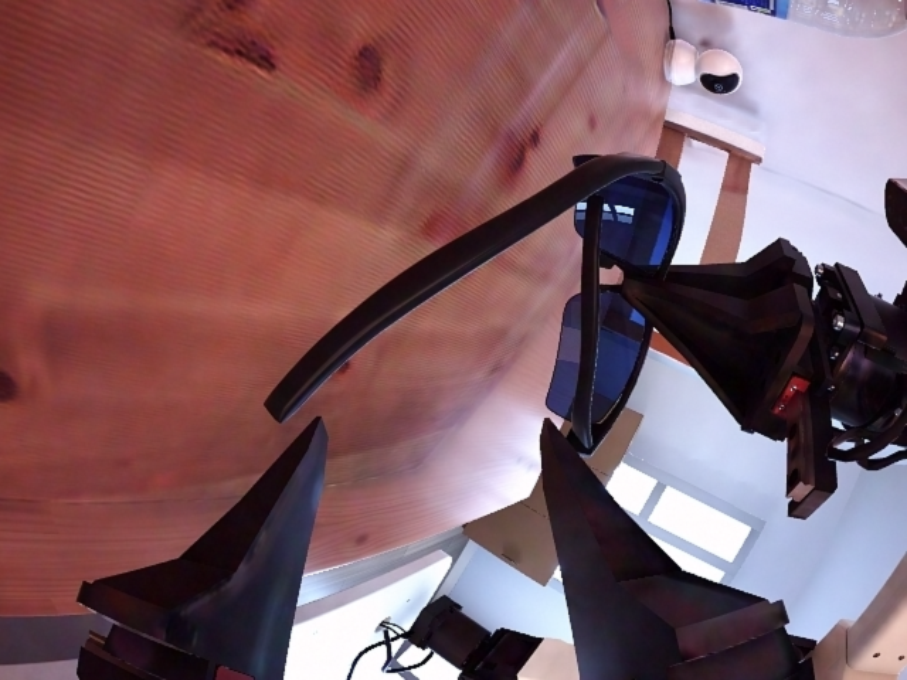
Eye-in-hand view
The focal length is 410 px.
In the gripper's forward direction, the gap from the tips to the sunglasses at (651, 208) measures 0.06 m.
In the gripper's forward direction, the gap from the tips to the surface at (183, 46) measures 0.04 m.
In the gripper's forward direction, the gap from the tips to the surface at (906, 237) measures 0.01 m.
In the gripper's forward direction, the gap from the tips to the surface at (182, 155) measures 0.04 m.
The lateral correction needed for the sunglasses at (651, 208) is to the right.
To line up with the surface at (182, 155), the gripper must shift left.
